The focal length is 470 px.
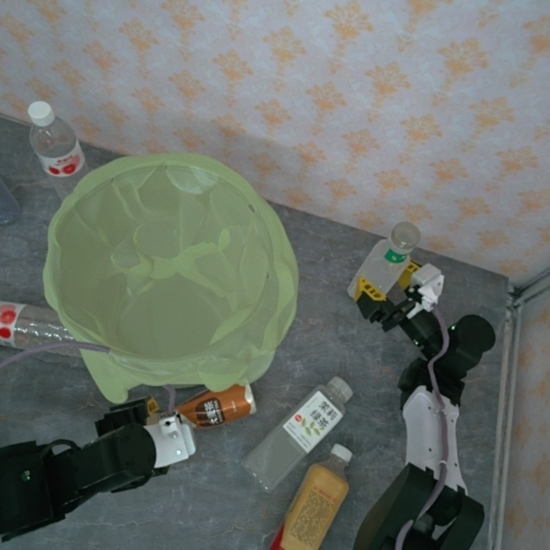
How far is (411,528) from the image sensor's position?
0.494 meters

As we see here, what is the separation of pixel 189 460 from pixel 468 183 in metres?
0.609

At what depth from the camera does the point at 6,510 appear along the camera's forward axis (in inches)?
17.16

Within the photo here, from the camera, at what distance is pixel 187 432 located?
60.3cm

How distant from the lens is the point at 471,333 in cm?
66.4

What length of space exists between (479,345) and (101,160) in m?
0.749

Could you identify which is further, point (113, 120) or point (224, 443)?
point (113, 120)

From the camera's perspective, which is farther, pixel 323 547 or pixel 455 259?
pixel 455 259

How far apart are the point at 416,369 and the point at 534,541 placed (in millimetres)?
320

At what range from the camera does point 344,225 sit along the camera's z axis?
0.926 m

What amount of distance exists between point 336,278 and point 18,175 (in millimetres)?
626

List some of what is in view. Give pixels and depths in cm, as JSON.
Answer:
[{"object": "green container", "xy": [171, 280], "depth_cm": 80.7}, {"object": "clear plastic bottle", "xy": [294, 440], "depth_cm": 70.1}]

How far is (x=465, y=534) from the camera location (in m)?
0.490

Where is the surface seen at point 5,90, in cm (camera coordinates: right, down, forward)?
(-50.6, -34.6, 88.9)

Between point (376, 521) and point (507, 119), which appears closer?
point (376, 521)

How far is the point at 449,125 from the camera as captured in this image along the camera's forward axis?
0.656m

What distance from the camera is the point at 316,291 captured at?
0.862 metres

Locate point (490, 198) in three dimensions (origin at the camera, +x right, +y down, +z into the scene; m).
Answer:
(0.343, -0.123, 0.755)
